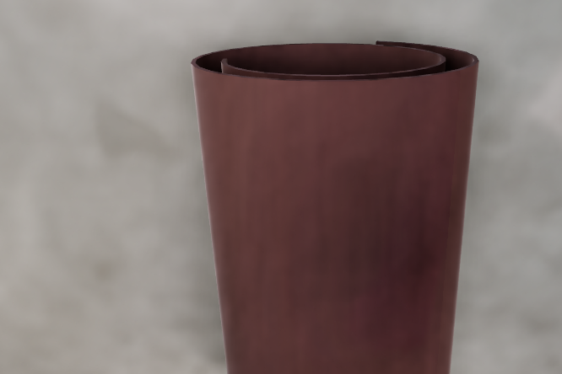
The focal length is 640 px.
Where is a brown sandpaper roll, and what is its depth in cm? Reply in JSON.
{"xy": [347, 243], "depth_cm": 11.6}
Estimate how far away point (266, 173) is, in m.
0.113
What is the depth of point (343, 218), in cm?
11.4
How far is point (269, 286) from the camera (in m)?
0.124
